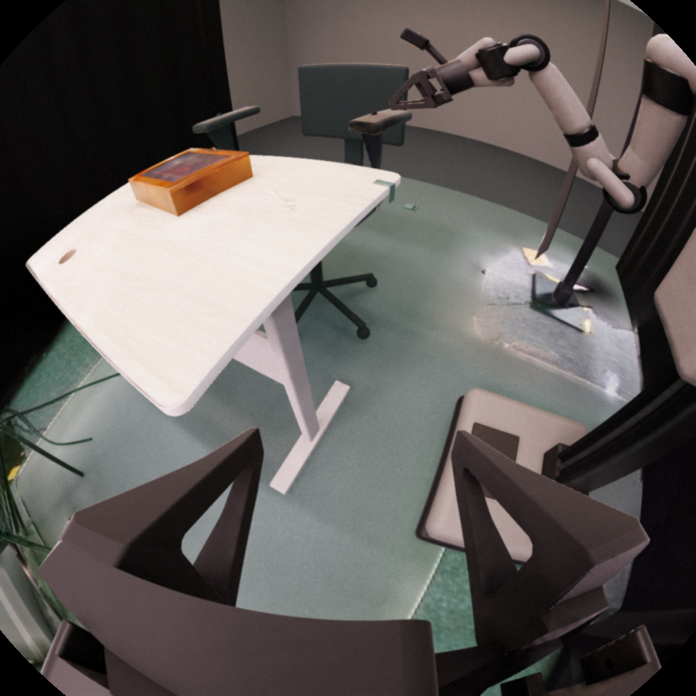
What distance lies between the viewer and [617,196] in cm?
32.8

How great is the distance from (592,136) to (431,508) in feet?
2.867

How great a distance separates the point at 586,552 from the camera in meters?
0.034

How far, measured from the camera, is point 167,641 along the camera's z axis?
0.081 feet

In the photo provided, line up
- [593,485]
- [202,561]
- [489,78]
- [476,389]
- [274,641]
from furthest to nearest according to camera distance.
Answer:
1. [476,389]
2. [593,485]
3. [489,78]
4. [202,561]
5. [274,641]

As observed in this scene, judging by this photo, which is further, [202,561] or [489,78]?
[489,78]

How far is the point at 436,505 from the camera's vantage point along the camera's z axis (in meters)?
0.694

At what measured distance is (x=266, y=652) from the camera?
26 mm

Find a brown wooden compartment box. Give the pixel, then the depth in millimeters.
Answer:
(193,170), 502 millimeters

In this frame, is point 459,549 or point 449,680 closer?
point 449,680

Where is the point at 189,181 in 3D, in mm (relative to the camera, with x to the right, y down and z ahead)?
(-294, -309, 462)

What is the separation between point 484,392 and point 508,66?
32.64 inches

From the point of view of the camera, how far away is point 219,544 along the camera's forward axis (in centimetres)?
8.1

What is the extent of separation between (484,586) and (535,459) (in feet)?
2.808

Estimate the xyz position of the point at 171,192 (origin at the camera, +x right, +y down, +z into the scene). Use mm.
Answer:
(-318, -282, 445)

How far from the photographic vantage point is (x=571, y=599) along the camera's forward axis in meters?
0.040

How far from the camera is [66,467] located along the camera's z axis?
0.765 meters

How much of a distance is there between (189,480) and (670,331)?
0.498 metres
